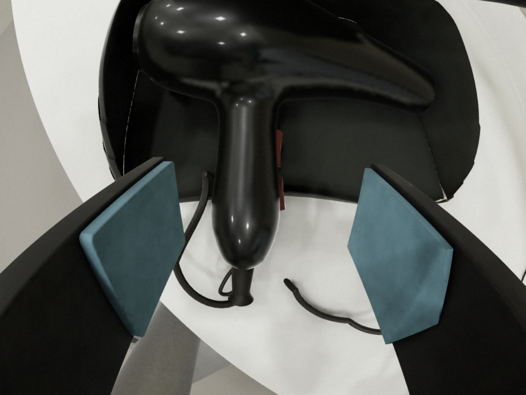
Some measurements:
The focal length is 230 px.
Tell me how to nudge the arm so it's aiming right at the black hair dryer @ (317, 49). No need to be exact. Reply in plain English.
Adjust 3 cm right and 6 cm up.

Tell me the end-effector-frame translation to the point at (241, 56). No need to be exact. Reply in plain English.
It's 1 cm left, 5 cm up and 5 cm forward in the gripper's frame.

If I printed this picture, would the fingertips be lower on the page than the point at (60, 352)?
No.

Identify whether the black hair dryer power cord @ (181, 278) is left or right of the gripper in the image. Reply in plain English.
Easy: left.

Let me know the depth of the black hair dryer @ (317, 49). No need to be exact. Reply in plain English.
I'd say 10 cm.

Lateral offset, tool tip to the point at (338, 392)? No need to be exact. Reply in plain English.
Maybe 9 cm right.

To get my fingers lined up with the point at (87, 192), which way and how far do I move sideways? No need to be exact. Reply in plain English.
My estimate is 15 cm left.

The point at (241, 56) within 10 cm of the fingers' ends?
yes

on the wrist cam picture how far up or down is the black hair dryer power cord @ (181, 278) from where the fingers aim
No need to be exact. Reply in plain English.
7 cm down in the wrist view.

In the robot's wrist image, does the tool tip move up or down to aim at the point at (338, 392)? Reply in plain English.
Down, in the image.

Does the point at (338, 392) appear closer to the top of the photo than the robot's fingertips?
No.

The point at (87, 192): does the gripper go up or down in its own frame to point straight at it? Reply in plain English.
The gripper should go down.

